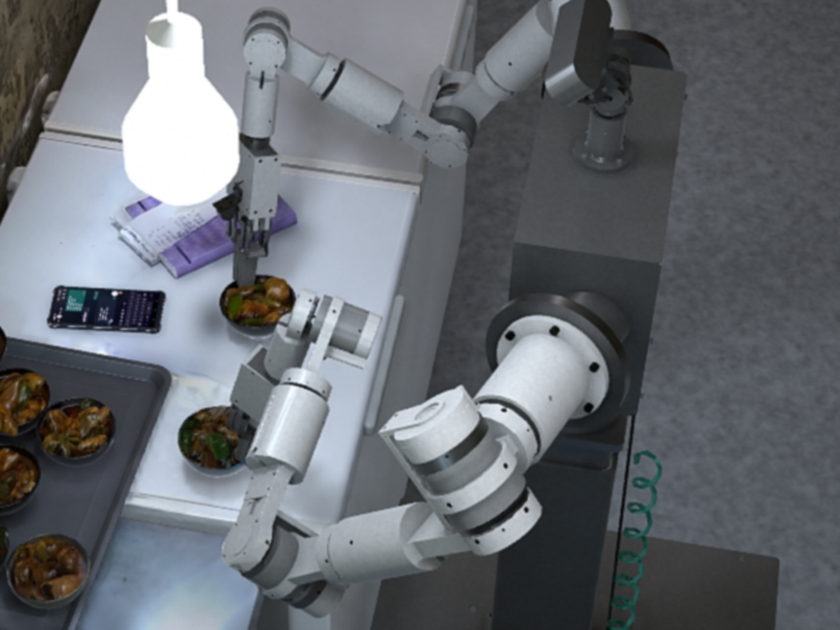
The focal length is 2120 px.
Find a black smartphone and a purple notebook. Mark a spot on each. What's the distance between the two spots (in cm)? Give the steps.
Black smartphone: at (76, 307), depth ≈ 307.0 cm
Purple notebook: at (190, 260), depth ≈ 312.5 cm
Gap in the image plane ≈ 17.4 cm
Depth gap = 312.5 − 307.0 = 5.5 cm
Straight-line distance = √(gap in the image plane² + depth gap²) = √(17.4² + 5.5²) = 18.2 cm
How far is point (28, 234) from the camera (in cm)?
318.4
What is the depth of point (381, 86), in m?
2.937
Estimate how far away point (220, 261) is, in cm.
315.9
